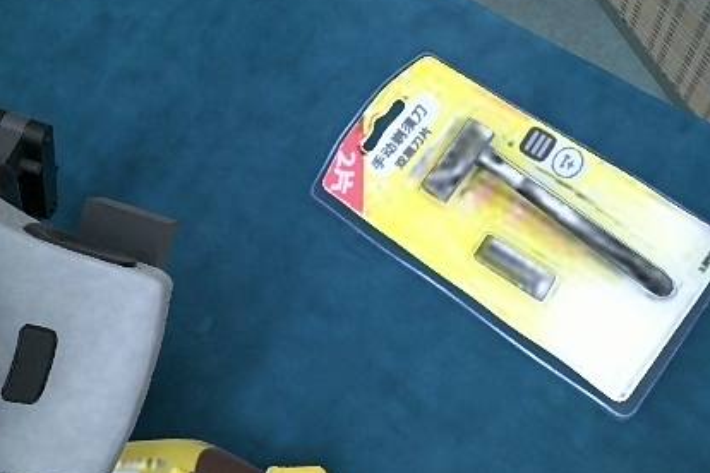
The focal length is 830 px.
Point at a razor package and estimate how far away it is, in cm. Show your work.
Position in the image: (434, 170)
Endpoints: (356, 114), (687, 335)
Size in the image = √((687 - 356)² + (335 - 114)²) = 398 px
Real size ≈ 19.8 cm
Depth = focal length × real size / size in the image = 830 × 19.8 / 398 = 41.3 cm
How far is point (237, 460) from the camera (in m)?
0.372
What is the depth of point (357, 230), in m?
0.424
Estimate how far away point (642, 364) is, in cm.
38.7
